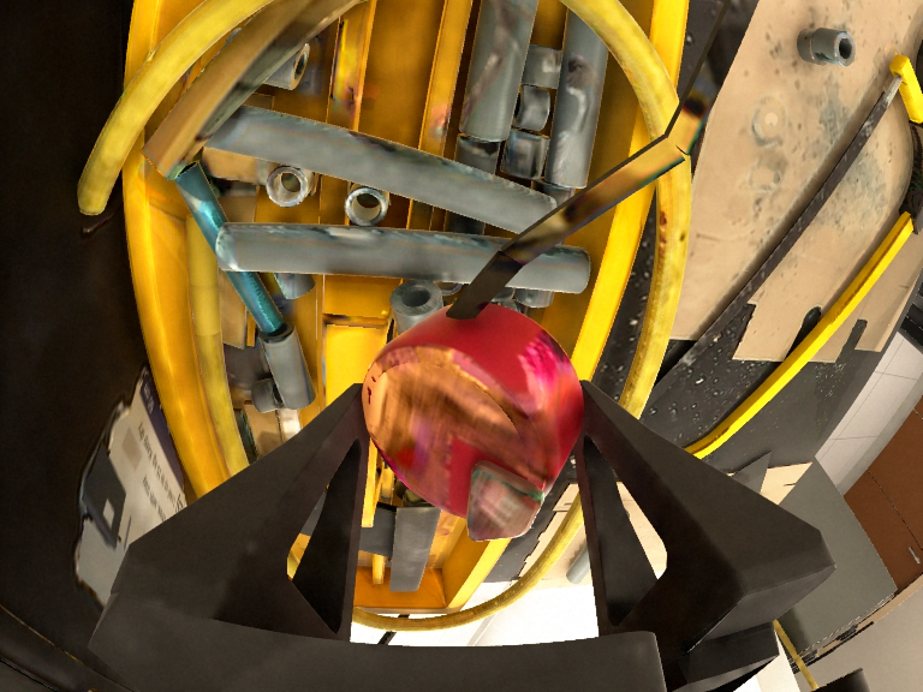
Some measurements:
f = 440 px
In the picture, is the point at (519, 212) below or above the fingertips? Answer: Above
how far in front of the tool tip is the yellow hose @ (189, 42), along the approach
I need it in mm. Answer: Approximately 42 mm
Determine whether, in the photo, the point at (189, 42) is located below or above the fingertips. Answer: Above
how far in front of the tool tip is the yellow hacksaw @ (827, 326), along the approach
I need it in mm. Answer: Approximately 119 mm
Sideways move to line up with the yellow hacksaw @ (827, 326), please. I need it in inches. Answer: Right by 10.5 in
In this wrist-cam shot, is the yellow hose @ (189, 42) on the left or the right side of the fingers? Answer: Left
